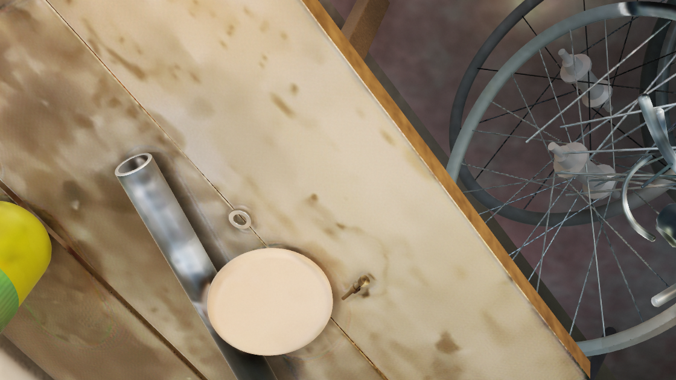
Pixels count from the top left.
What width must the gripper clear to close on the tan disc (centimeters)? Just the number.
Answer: 8.8
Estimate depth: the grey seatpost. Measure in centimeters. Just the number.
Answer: 57.6
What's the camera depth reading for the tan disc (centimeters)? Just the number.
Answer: 63.2
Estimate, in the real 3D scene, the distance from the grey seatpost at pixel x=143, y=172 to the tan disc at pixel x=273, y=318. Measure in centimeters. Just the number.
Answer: 14.1
